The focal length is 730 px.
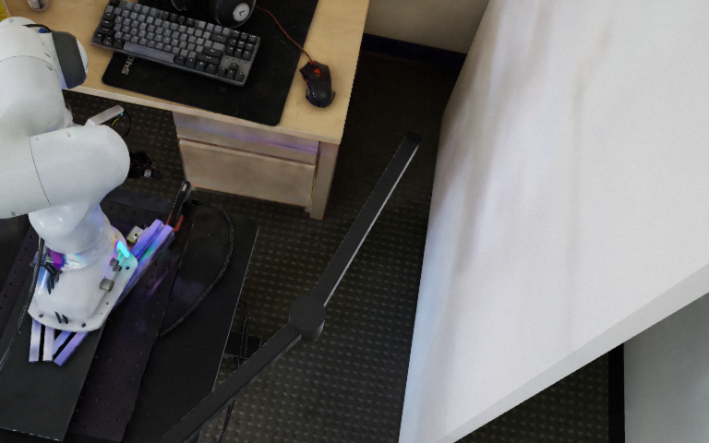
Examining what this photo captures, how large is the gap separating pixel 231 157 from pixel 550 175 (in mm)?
1177

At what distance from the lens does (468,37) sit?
2.53 m

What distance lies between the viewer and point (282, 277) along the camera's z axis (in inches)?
89.40

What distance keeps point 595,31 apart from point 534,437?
1.45m

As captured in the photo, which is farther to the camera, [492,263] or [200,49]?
[200,49]

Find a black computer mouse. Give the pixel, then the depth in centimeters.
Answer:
(320,75), 163.7 centimeters

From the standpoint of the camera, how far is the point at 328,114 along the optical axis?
164.1 cm

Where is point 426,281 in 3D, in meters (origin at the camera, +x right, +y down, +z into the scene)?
(0.216, 0.177, 2.166)

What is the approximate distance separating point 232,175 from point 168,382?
0.93 m

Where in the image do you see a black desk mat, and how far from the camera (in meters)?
[274,53], 1.690 meters

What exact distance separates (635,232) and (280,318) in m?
1.56

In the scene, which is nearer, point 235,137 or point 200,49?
point 200,49

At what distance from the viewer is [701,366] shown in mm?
1752

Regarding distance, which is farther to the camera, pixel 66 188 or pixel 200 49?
pixel 200 49

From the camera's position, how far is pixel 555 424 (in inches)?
85.66

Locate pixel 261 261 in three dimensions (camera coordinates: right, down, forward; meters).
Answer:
(-0.292, 0.126, 2.285)

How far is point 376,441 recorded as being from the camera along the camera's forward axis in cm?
209.4

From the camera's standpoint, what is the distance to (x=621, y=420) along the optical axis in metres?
2.11

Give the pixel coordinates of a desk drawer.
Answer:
(259, 183)

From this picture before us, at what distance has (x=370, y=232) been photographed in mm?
2370
